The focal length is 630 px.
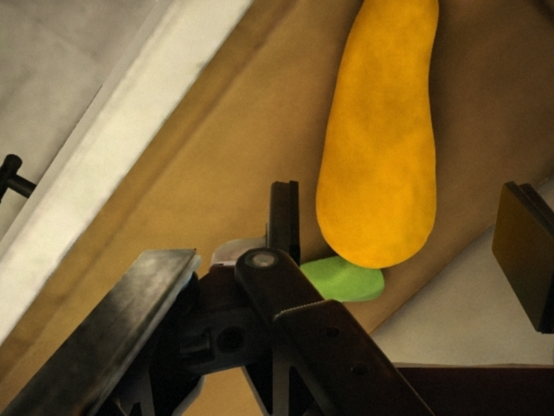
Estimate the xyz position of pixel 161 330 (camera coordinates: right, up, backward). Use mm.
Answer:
(-20, -21, -109)

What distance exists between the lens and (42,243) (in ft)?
0.520

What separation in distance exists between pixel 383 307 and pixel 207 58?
18.4 cm

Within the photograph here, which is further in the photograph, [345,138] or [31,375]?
[31,375]

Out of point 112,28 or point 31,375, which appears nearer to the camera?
point 31,375

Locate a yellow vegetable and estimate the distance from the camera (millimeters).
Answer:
[393, 165], 197 millimeters

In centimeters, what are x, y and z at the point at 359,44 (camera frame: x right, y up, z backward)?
(2.4, 4.8, -18.3)

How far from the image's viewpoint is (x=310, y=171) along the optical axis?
0.232 m

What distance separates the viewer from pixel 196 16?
0.127 meters

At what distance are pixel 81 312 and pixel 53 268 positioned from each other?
106 mm

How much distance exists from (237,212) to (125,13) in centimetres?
51.6

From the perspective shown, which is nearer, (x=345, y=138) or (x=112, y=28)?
(x=345, y=138)

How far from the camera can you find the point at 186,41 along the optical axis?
13.0 cm

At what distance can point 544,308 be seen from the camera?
13.7cm

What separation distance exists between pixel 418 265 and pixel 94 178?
0.168 meters

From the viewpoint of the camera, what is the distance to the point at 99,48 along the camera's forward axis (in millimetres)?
706

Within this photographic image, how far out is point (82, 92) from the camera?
0.734 meters

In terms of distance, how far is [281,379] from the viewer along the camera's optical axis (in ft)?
0.347
